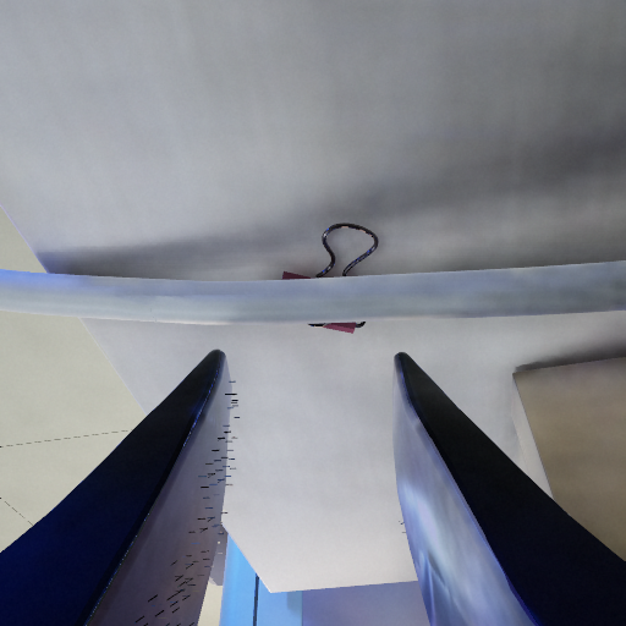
[request] With 6cm more along my pointing direction, would I still be short of the spot at pixel column 358, row 515? Reply YES or NO.
[reply] NO.
[request] To grab the spot at pixel column 177, row 333, do I steer left or right?
[reply] left
[request] What's the distance from the claw tips to the spot at pixel column 281, row 61? [centimeters] A rough figure will do. Number only.
[reply] 5
